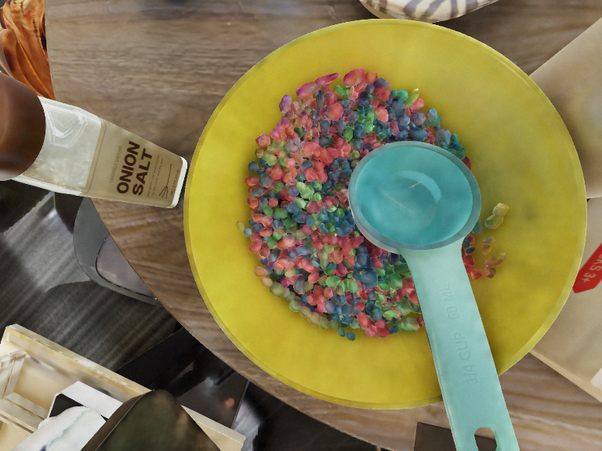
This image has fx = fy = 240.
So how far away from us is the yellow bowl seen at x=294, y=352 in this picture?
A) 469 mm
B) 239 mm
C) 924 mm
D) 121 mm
D

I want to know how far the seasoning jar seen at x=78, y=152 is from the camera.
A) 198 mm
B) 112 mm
B

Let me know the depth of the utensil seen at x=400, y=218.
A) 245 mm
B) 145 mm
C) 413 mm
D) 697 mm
B

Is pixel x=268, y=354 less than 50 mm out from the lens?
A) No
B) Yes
A

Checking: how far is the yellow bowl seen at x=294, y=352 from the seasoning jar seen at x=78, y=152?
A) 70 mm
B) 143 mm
B

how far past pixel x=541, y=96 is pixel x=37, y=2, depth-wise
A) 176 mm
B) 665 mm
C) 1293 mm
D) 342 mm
D

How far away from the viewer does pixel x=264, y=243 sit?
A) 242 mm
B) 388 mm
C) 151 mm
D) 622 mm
C

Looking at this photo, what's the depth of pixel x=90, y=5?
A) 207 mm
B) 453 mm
A

